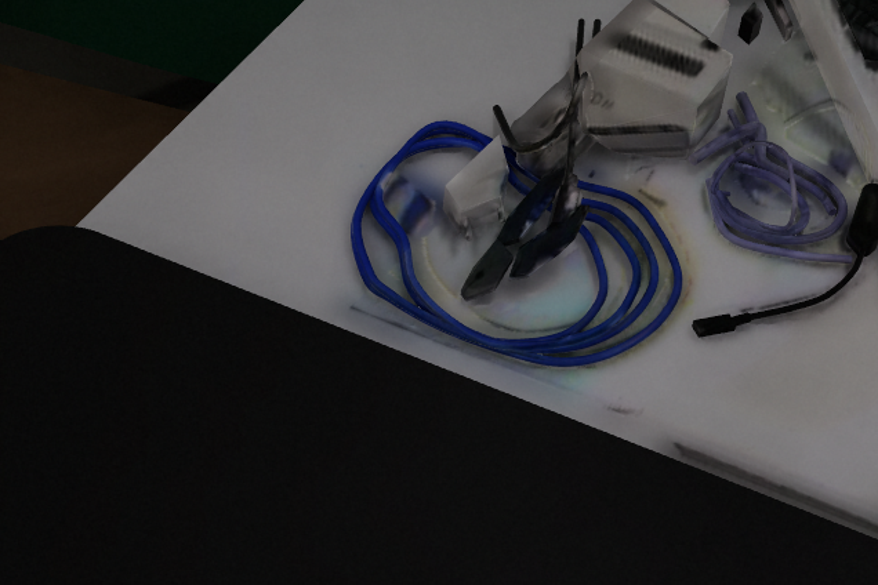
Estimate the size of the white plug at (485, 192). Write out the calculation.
Real size: about 5.9 cm
Endpoints: (452, 224), (509, 170)
Size in the image = sqrt((509 - 452)^2 + (224 - 170)^2) = 79 px
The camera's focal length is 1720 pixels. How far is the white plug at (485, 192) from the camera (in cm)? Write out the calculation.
Depth = focal length * real size / size in the image = 1720 * 5.9 / 79 = 128.5 cm
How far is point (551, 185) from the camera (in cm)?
123.3
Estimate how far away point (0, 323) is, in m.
1.078
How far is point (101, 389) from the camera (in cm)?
104.5
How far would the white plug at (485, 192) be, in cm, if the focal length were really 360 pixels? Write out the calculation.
Depth = focal length * real size / size in the image = 360 * 5.9 / 79 = 26.9 cm
